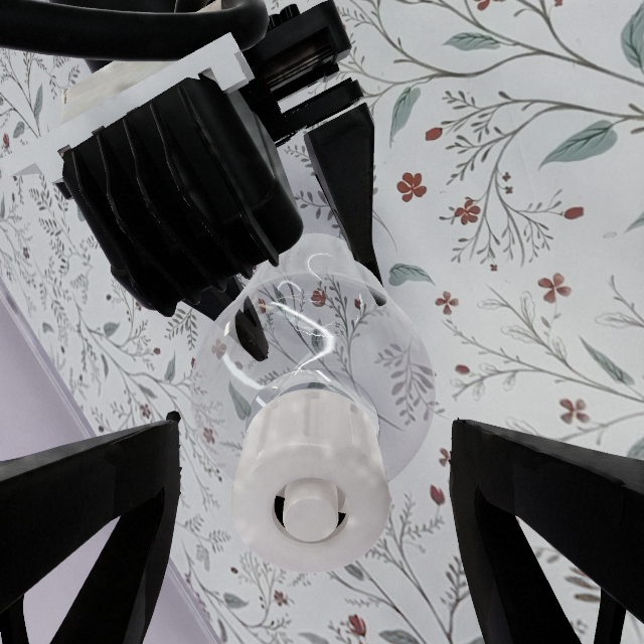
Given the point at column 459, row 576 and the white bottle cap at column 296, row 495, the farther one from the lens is the point at column 459, row 576.
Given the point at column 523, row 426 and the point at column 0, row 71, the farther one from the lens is the point at column 0, row 71.
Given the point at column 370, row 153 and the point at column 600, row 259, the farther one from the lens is the point at column 600, row 259.
